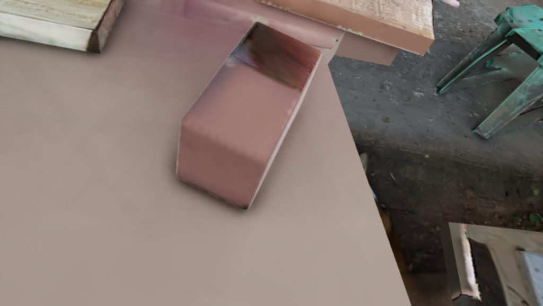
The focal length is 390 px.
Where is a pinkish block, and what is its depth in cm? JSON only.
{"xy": [241, 98], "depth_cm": 19.6}
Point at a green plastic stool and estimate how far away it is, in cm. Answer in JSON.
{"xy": [527, 21], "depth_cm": 150.8}
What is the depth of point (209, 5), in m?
0.32
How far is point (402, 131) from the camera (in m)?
1.45
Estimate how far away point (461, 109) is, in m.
1.62
